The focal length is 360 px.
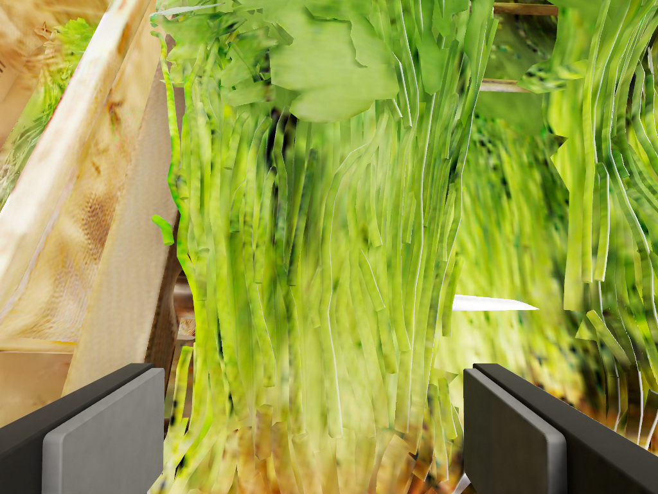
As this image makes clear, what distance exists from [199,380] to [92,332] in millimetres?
56

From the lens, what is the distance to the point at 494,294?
14.8 cm

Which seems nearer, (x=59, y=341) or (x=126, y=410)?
(x=126, y=410)

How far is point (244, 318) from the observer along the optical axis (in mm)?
103

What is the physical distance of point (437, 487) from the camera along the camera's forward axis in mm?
108

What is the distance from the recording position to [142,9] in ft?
1.157

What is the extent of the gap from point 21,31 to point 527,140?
0.949 m

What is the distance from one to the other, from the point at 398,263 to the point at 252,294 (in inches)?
1.62

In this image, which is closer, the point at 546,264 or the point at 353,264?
the point at 353,264

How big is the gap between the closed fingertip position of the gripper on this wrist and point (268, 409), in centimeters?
1.2

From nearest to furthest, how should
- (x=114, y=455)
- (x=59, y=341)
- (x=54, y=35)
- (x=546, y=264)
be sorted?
(x=114, y=455) < (x=546, y=264) < (x=59, y=341) < (x=54, y=35)

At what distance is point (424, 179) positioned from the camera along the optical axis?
11.6cm

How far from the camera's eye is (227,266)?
0.351ft

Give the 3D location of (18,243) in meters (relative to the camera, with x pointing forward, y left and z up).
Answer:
(0.249, 0.216, 0.002)

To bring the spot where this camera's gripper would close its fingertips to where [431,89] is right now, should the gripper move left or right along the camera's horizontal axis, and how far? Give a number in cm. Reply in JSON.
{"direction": "right", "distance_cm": 3.3}

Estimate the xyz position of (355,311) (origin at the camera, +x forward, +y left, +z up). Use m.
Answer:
(0.095, -0.007, -0.017)

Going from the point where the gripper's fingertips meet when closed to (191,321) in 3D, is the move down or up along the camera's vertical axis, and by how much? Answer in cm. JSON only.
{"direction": "down", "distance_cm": 12.0}

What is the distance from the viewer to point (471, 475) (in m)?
0.087

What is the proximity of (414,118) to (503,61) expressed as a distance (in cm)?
13.8

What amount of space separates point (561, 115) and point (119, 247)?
17.8 cm

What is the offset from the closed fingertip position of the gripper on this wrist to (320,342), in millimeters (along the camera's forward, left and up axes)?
(1, -2, 20)

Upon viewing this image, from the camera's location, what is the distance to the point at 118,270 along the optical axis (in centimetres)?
13.9

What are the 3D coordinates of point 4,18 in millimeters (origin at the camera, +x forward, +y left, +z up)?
(668, 604, 425)

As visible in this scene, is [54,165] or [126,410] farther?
[54,165]

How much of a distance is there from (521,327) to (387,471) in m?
0.083

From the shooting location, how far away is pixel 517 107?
7.25 inches

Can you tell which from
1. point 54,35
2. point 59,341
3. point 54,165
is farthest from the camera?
point 54,35
